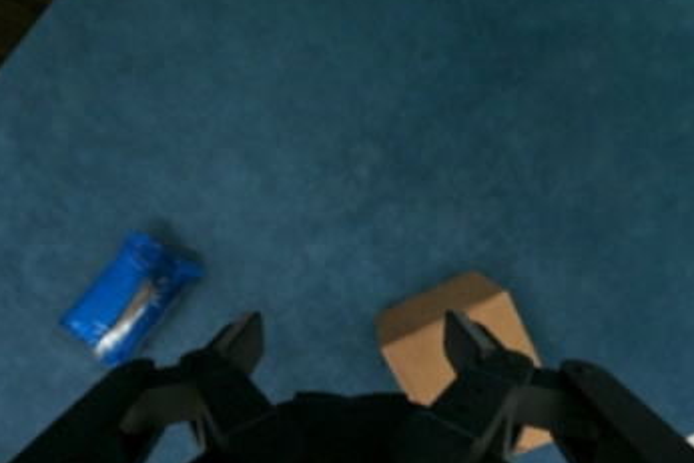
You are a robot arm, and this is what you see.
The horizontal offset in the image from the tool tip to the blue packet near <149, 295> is 0.15 meters left.
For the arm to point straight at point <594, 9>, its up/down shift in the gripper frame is 0.18 meters up.
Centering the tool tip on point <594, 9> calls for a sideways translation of 0.16 meters right.
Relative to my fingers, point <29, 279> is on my left.
